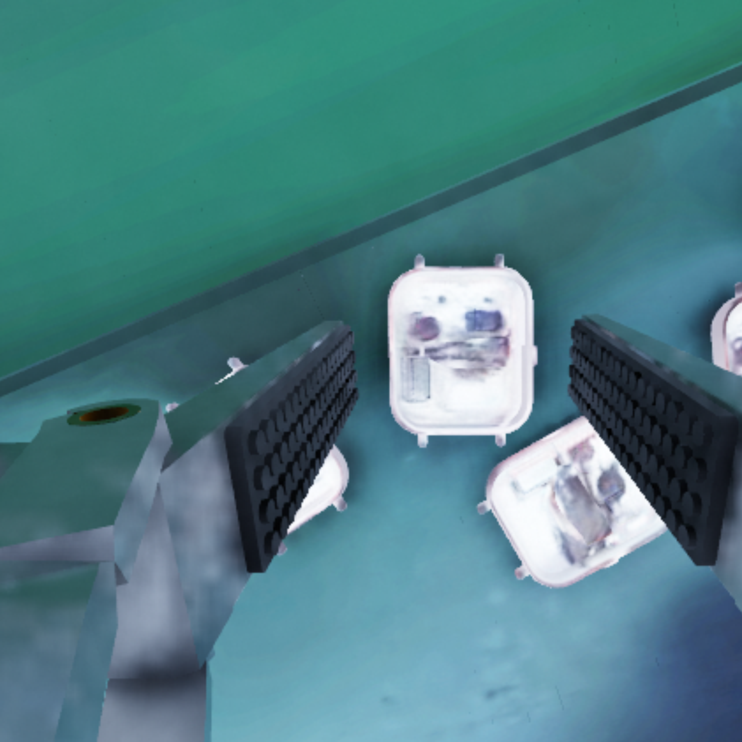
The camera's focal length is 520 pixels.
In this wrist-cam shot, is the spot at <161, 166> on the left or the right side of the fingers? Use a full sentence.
To grasp the spot at <161, 166>, the jaws have to slide left.
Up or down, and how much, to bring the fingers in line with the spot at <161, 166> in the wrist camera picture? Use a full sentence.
In the end effector frame, the vertical misalignment between the approach axis and the spot at <161, 166> is 0.05 metres up.
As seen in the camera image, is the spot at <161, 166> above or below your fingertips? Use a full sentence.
The spot at <161, 166> appears above the fingertips in the camera image.
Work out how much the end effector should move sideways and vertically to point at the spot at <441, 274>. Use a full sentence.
Aiming the tool tip at the spot at <441, 274> without moving forward requires 0.01 metres left and 0.02 metres up.
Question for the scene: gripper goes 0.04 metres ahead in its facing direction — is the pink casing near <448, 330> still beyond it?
no
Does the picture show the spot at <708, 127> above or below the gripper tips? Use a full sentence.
In the picture, the spot at <708, 127> is above the gripper tips.
